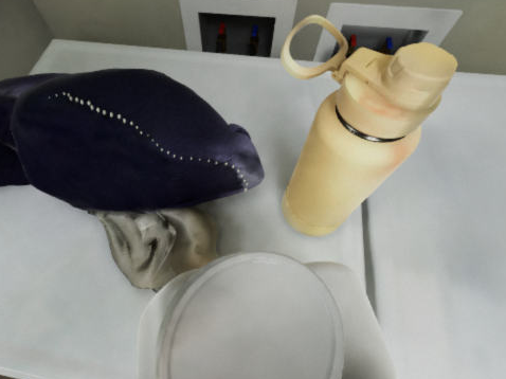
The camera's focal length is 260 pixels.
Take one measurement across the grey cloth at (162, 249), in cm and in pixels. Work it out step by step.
Physical span ≈ 15.5 cm
Edges: (111, 251), (215, 248)
Span in pixels = √((215 − 111)² + (251 − 248)²) = 104 px
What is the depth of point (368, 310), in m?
0.139
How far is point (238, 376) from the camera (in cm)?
7.1
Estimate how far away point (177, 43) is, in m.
0.726
